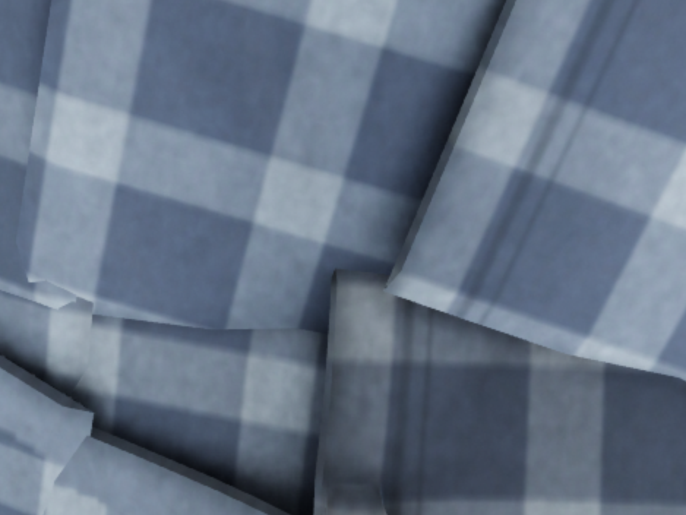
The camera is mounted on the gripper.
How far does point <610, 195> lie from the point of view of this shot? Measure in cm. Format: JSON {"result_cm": 21.0}
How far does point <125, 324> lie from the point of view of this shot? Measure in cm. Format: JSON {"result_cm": 24.2}
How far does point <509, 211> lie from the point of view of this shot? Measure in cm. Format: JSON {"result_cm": 21.3}
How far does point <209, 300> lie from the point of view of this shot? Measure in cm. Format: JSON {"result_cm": 23.6}
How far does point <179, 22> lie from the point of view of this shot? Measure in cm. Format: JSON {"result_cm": 21.0}
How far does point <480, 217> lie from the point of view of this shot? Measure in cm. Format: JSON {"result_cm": 21.3}
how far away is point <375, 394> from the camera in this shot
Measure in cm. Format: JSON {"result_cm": 22.7}
